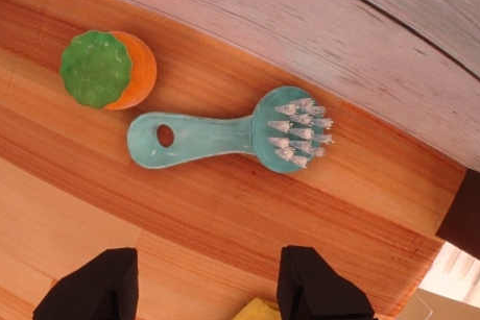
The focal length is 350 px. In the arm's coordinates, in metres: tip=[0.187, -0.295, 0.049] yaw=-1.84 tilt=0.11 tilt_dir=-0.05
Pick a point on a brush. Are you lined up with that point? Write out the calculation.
Brush: pixel (283, 142)
Spot straight below the gripper: (214, 216)
Error right in the picture ~ 0.027 m
Error up in the picture ~ 0.045 m
Picture right, in the arm's axes = (cos(yaw), sin(yaw)) = (cos(-1.84), sin(-1.84)) = (-0.266, -0.964)
Picture up, in the arm's axes = (-sin(yaw), cos(yaw)) = (0.964, -0.266)
Move = error right * picture right + error up * picture up = 0.027 * (-0.266, -0.964) + 0.045 * (0.964, -0.266) = (0.036, -0.038) m
Goal = tip + move = (0.187, -0.295) + (0.036, -0.038) = (0.223, -0.333) m
Length of the move = sqrt(0.036**2 + (-0.038)**2) = 0.052 m
Lined up (within 0.02 m)? 0.052 >= 0.02, so no
